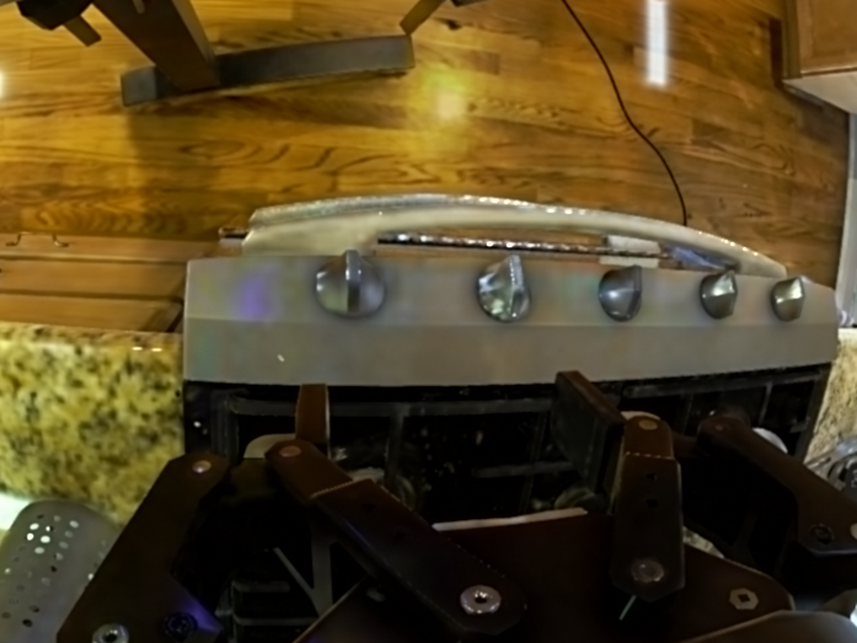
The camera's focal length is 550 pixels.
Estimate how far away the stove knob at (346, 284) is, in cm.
40.7
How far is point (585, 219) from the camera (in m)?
0.505
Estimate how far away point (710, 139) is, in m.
1.418
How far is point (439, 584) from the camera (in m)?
0.066
